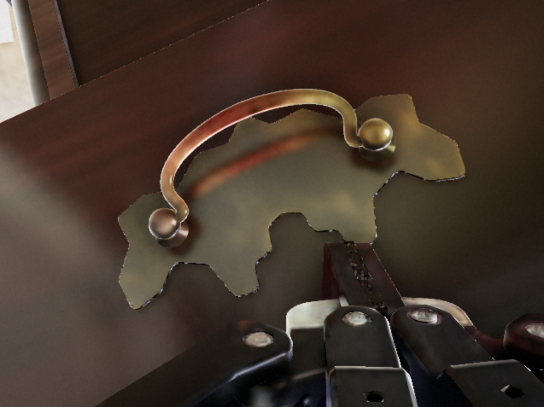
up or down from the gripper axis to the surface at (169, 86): up
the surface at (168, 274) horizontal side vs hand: left
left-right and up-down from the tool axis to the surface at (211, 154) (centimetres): 3.3 to the left; 2.0 up
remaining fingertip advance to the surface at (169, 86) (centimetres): 6.9
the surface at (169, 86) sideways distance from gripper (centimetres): 4.7 to the left
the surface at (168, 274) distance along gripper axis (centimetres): 2.1
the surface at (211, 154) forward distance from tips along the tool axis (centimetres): 4.5
